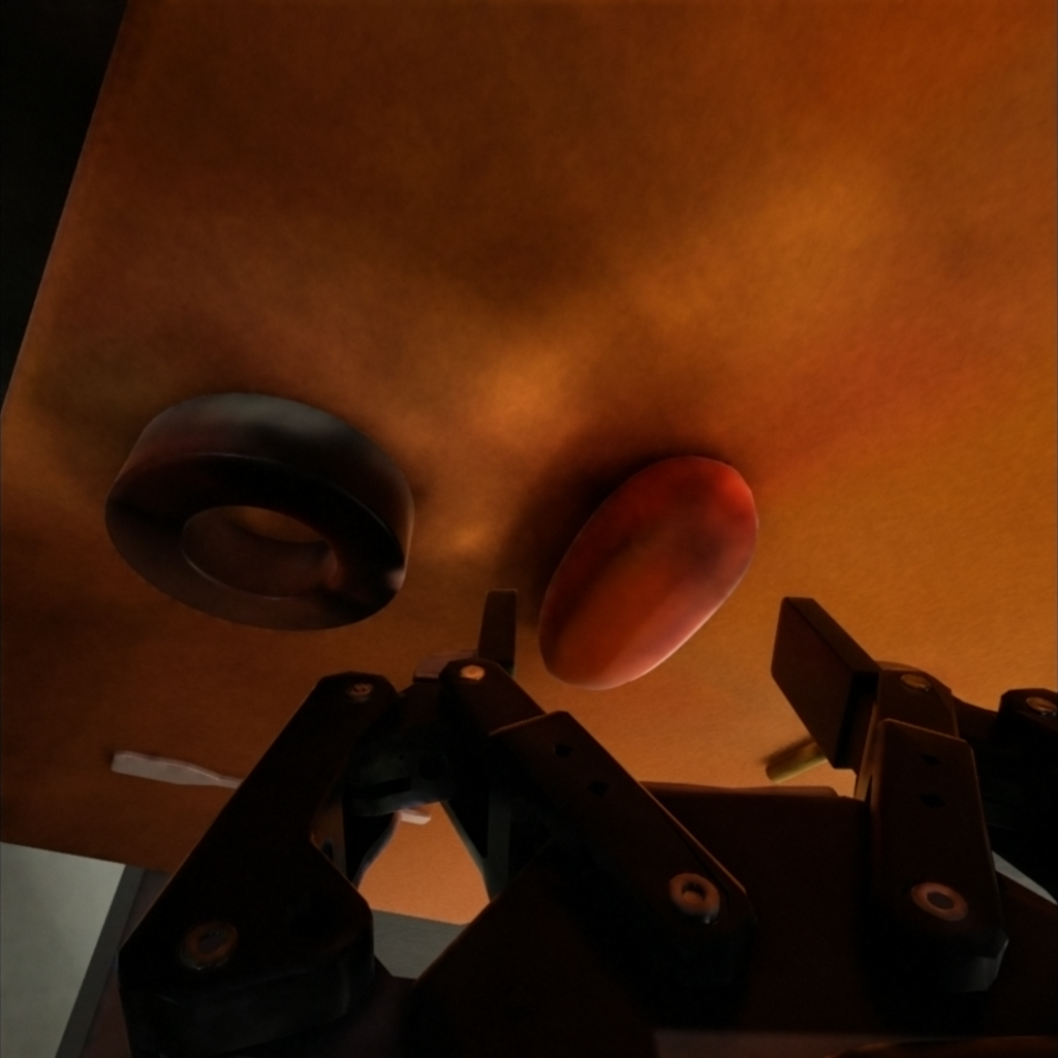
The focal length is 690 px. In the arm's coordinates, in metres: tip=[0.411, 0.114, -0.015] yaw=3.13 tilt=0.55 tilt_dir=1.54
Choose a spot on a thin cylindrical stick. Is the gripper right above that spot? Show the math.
Thin cylindrical stick: at (795, 767)
Where the gripper would land: (634, 554)
Error right in the picture ≈ 0.083 m
Error up in the picture ≈ -0.126 m
Picture right, in the arm's axes = (cos(yaw), sin(yaw)) = (cos(3.13), sin(3.13)) = (-1.000, 0.012)
Picture up, in the arm's axes = (-sin(yaw), cos(yaw)) = (-0.012, -1.000)
Move = error right × picture right + error up × picture up = 0.083 × (-1.000, 0.012) + (-0.126) × (-0.012, -1.000) = (-0.081, 0.127) m
New position = tip + move = (0.411, 0.114) + (-0.081, 0.127) = (0.330, 0.241) m
Length of the move = √((-0.081)² + 0.127²) = 0.151 m
Lined up (within 0.02 m)? 0.151 ≥ 0.02, so no
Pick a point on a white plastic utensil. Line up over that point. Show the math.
White plastic utensil: at (148, 761)
Where the gripper would land: (634, 554)
Error right in the picture ≈ -0.187 m
Error up in the picture ≈ -0.154 m
Picture right, in the arm's axes = (cos(yaw), sin(yaw)) = (cos(3.13), sin(3.13)) = (-1.000, 0.012)
Picture up, in the arm's axes = (-sin(yaw), cos(yaw)) = (-0.012, -1.000)
Move = error right × picture right + error up × picture up = -0.187 × (-1.000, 0.012) + (-0.154) × (-0.012, -1.000) = (0.189, 0.152) m
New position = tip + move = (0.411, 0.114) + (0.189, 0.152) = (0.600, 0.266) m
Length of the move = √(0.189² + 0.152²) = 0.243 m
Already lined up (within 0.02 m)? 0.243 ≥ 0.02, so no
